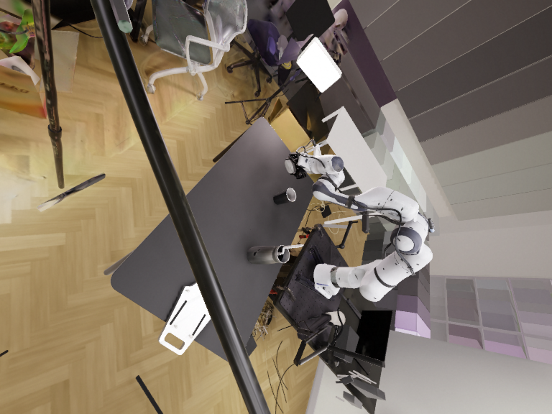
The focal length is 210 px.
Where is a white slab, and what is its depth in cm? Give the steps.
Location: (185, 326)
Endpoints: (171, 310), (204, 326)
Size in the image = √((204 - 171)² + (326 - 310)²) = 37 px
Real size ≈ 15.9 cm
Distance from the camera = focal length · real size / size in the image = 210 · 15.9 / 37 = 90.2 cm
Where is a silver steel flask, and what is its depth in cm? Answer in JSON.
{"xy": [265, 254], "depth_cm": 102.2}
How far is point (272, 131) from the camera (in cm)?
148.3
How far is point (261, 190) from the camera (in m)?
1.302
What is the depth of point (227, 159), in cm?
119.2
